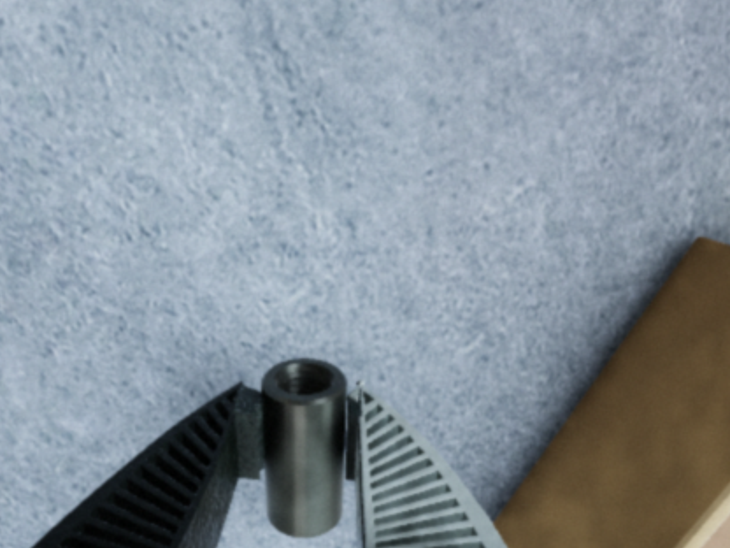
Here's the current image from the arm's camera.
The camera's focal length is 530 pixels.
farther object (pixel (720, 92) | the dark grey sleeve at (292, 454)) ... pixel (720, 92)
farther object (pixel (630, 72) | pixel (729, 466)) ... pixel (630, 72)
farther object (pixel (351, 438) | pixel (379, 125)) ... pixel (379, 125)
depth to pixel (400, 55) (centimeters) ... 13.0
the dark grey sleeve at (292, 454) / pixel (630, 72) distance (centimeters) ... 12.2
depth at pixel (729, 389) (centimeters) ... 12.6
